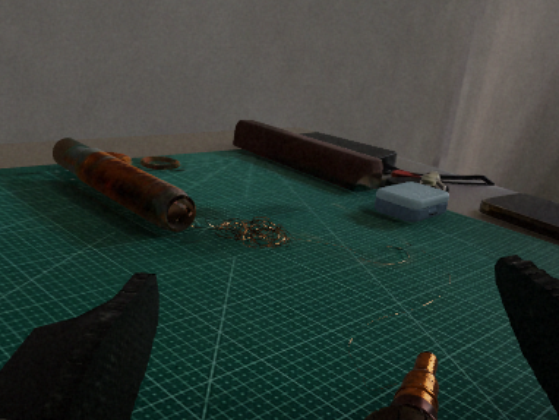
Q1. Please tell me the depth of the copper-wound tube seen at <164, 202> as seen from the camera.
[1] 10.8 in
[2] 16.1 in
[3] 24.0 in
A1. [2]

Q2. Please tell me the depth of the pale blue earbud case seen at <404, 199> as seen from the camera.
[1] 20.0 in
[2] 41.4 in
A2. [1]

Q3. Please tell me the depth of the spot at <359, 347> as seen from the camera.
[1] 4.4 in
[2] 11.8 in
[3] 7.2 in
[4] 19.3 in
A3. [2]

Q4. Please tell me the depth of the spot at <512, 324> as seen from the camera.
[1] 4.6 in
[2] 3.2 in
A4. [1]

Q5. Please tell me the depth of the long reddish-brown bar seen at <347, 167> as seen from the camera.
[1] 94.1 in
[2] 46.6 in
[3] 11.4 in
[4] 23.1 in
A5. [4]

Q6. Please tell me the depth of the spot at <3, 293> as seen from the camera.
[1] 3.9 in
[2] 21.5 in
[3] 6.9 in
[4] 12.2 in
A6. [4]

